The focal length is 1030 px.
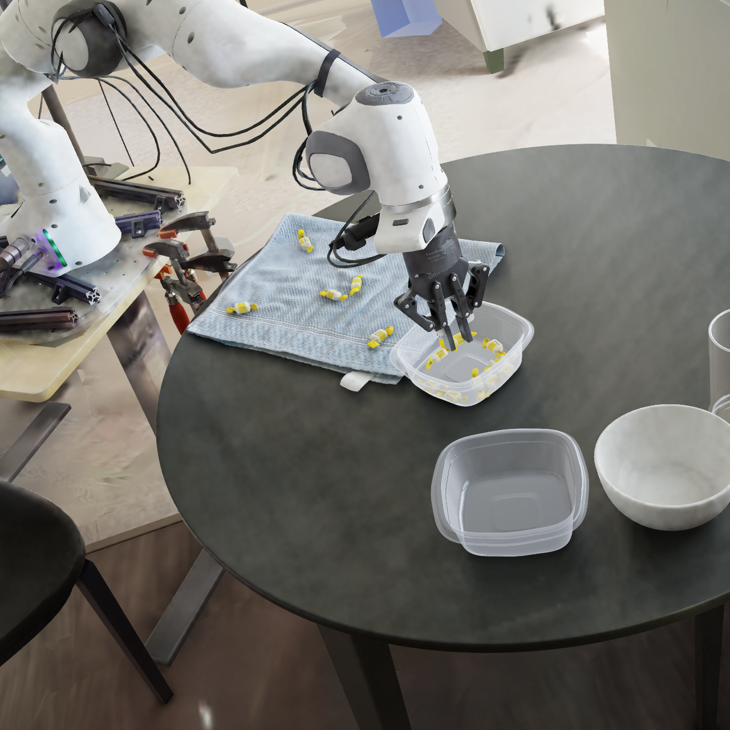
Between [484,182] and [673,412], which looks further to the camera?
[484,182]

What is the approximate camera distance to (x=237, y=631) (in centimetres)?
214.4

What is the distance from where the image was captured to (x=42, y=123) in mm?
1699

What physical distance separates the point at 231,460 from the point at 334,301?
344mm

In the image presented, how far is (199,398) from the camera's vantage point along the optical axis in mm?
1538

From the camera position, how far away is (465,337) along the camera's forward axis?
4.560 feet

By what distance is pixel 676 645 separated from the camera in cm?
188.7

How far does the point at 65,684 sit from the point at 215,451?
97.7cm

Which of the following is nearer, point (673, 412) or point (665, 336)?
point (673, 412)

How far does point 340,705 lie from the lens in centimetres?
195.4

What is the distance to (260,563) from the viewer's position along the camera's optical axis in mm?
1264

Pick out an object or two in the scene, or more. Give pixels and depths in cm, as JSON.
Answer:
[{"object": "empty clear lunch box", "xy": [544, 477], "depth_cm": 126.6}, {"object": "white bowl", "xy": [674, 442], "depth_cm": 122.0}, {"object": "chair", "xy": [28, 543], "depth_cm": 178.9}]

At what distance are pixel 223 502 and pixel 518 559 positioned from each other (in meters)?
0.405

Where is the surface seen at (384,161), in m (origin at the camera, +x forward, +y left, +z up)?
(1.225, -0.023, 0.241)

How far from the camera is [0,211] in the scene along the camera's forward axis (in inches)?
80.27

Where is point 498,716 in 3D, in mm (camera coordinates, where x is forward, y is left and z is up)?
(1861, -241, -632)

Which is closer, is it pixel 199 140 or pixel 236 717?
pixel 199 140

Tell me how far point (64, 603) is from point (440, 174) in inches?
40.88
